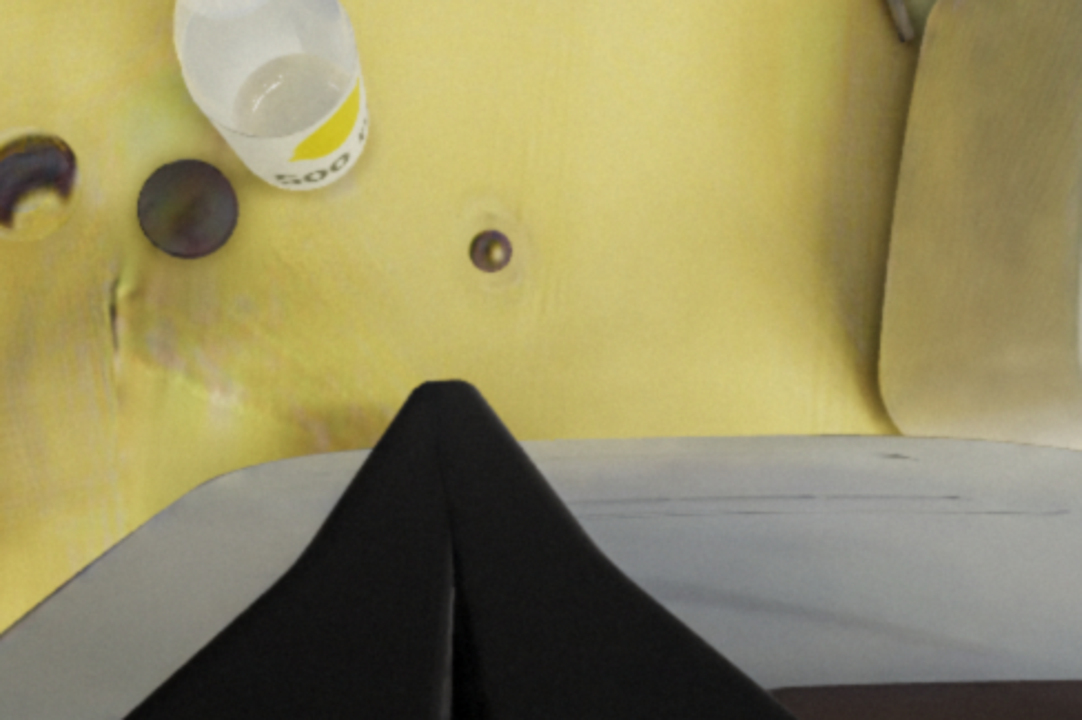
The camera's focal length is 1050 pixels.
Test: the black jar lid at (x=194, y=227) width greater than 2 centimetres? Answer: yes
